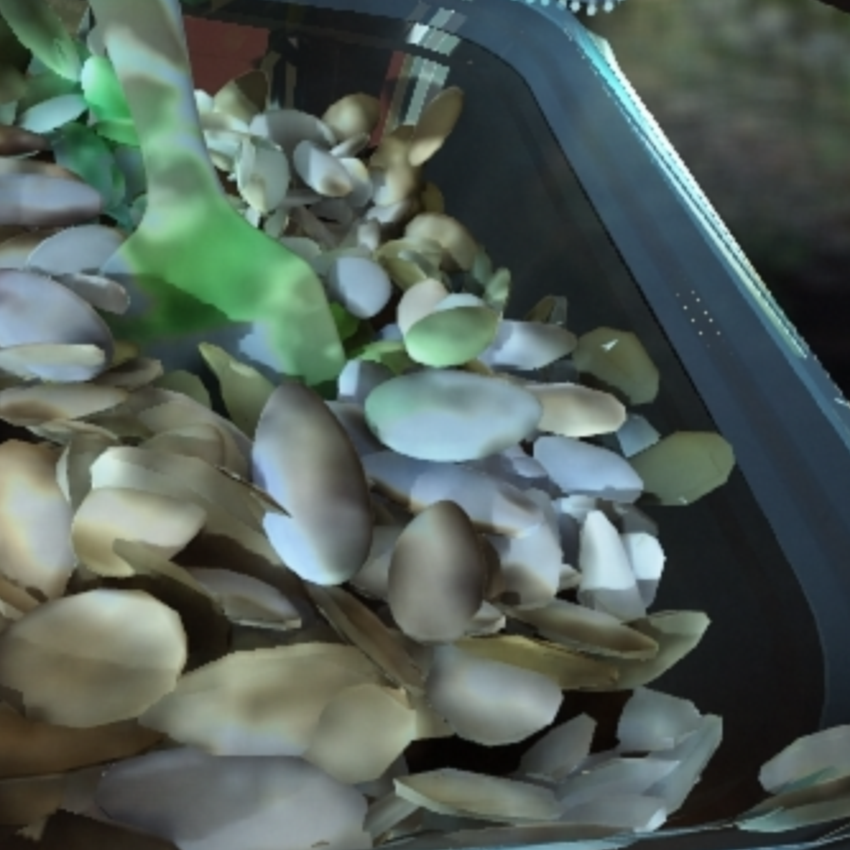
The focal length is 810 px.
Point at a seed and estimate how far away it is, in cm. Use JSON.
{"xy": [425, 427], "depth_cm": 10.0}
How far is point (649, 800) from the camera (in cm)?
7.5
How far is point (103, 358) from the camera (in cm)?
9.8
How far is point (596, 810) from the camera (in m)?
0.08
